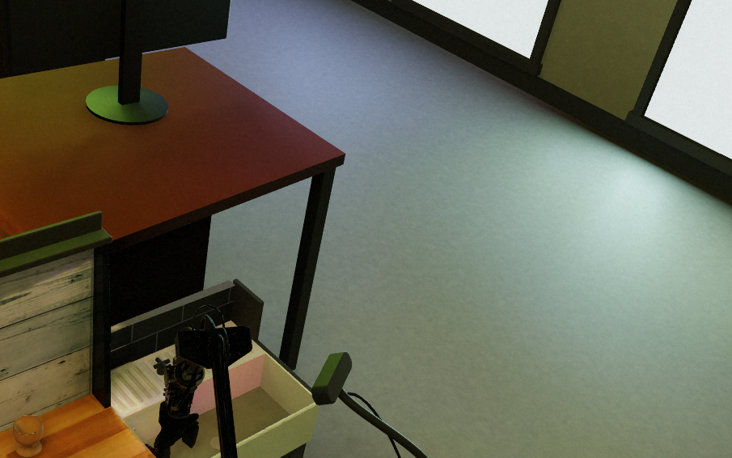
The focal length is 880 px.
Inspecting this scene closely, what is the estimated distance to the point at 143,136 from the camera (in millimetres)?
2064

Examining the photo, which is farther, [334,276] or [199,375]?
[334,276]

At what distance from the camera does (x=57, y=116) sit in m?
2.065

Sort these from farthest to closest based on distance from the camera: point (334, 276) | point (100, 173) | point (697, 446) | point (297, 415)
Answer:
point (334, 276) → point (697, 446) → point (100, 173) → point (297, 415)

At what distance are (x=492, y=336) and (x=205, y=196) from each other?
4.248ft

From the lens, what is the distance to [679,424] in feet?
8.816

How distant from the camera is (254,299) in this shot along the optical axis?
69.42 inches

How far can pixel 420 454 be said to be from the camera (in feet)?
3.874

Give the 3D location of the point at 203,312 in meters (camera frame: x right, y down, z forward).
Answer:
(-0.328, 0.169, 1.764)

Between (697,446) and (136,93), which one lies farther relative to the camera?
(697,446)

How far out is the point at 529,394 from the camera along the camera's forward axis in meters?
2.665

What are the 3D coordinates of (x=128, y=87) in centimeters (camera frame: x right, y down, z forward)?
(-57.6, -34.2, 212.8)

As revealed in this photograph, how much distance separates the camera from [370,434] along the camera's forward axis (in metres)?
2.396

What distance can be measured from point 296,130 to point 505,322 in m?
1.103

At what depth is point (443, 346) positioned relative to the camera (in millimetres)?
2774

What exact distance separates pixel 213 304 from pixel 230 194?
27.4cm

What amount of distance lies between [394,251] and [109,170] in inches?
56.54
